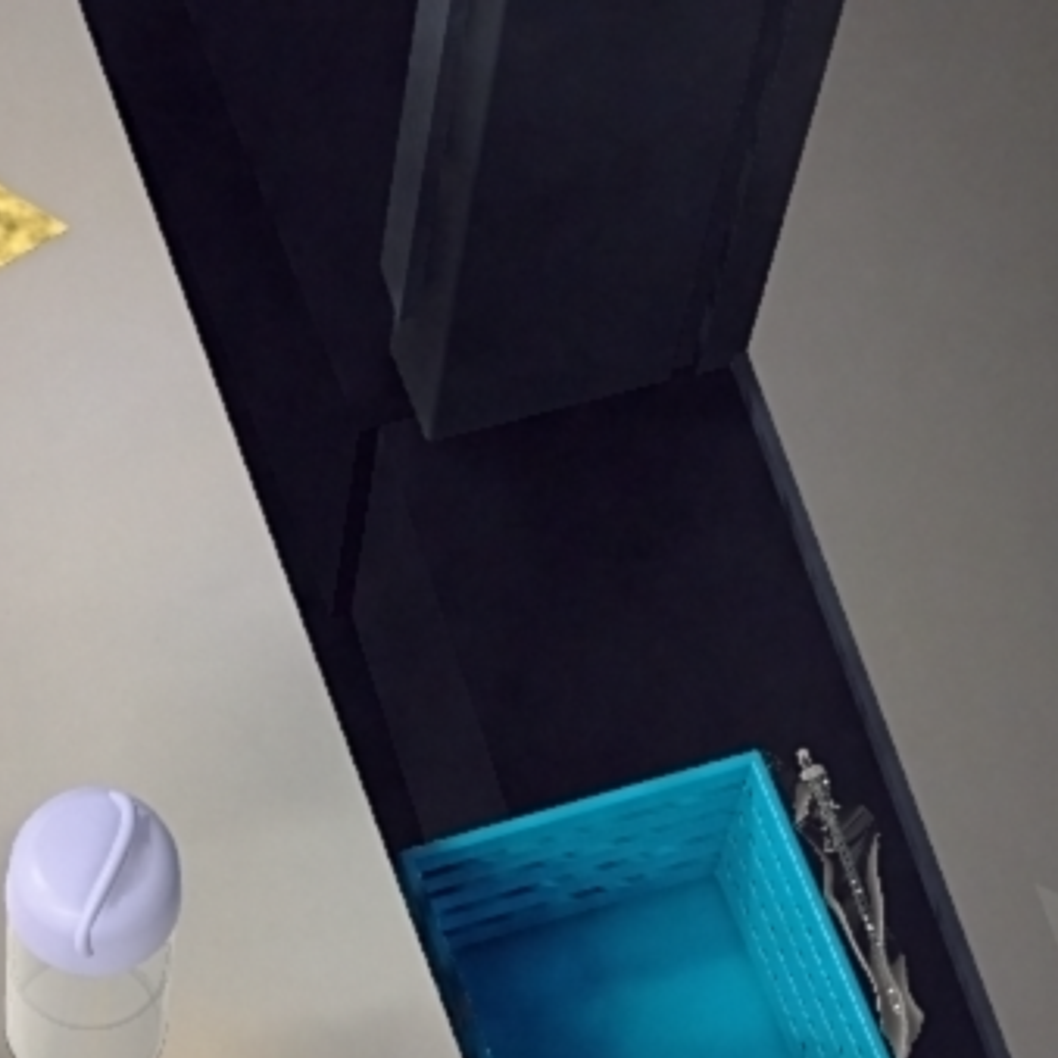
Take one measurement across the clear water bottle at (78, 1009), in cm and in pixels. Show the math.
Real span ≈ 6.1 cm
Opposite edges: (6, 1003), (168, 1017)
Span in the image = √((168 − 6)² + (1017 − 1003)²) = 163 px
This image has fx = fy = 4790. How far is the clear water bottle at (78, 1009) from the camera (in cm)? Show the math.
Depth = focal length × real span / span in the image = 4790 × 6.1 / 163 = 179.3 cm
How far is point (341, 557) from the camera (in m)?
2.761
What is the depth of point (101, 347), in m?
1.993
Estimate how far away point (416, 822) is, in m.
2.770
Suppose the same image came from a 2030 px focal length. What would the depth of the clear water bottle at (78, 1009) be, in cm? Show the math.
Depth = focal length × real span / span in the image = 2030 × 6.1 / 163 = 76.0 cm
